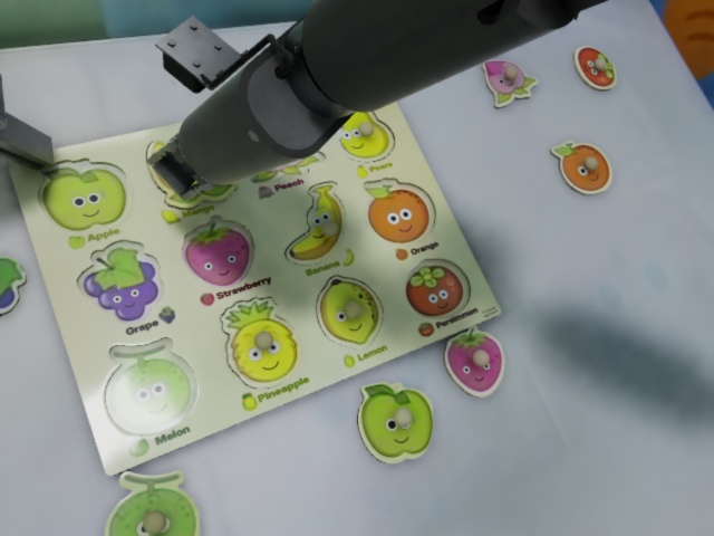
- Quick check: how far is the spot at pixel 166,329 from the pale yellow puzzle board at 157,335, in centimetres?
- Roughly 0.7 centimetres in a straight line.
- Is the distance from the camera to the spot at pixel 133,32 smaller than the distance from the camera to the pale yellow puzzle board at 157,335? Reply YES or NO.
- NO
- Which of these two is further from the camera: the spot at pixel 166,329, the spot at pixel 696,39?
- The spot at pixel 696,39 lies farther out.
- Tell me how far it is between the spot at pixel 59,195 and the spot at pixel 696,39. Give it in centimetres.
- roughly 67.2 centimetres
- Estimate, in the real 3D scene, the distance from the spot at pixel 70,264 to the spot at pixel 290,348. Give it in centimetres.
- I'd say 15.4 centimetres.
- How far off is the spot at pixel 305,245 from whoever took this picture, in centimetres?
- The depth is 42.5 centimetres.
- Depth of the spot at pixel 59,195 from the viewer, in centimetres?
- About 39.3 centimetres from the camera.
